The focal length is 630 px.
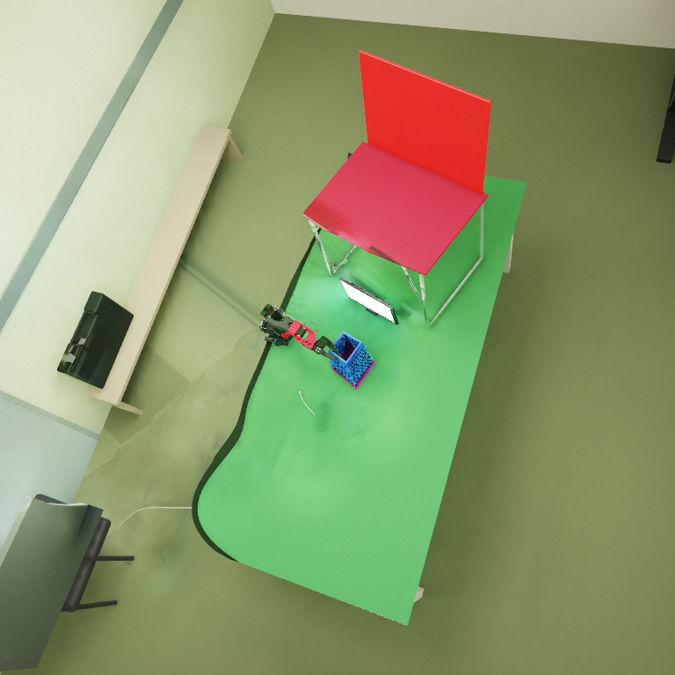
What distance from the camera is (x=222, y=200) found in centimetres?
380.7

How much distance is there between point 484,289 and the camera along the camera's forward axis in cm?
249.1

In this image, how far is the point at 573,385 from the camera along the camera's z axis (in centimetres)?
302.8

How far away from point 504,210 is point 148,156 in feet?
6.149

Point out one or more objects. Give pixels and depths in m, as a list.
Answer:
- flat rectangular panel (386,312): 2.453 m
- black case (80,353): 2.999 m
- blue mesh basket (352,356): 2.336 m
- dark chair (31,608): 2.550 m

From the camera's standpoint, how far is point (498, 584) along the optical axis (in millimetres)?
2824

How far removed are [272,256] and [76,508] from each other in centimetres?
167.4

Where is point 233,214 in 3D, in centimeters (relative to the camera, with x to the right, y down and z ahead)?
(-61.7, -72.6, 375.8)

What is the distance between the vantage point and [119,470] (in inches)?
133.51

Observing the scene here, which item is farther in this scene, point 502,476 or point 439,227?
point 502,476

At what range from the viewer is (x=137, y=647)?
10.086 ft

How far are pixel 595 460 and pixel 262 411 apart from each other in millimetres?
1548

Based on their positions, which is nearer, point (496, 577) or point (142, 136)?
point (496, 577)

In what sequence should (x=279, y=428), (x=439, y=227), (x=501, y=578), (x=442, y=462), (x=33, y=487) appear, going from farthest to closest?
(x=33, y=487) → (x=501, y=578) → (x=279, y=428) → (x=442, y=462) → (x=439, y=227)

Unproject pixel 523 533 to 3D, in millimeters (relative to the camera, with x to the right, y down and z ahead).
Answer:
(840, 884, 2869)

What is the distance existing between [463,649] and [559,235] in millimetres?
2050

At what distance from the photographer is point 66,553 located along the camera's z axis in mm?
2680

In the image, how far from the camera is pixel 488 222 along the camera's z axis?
257.9 centimetres
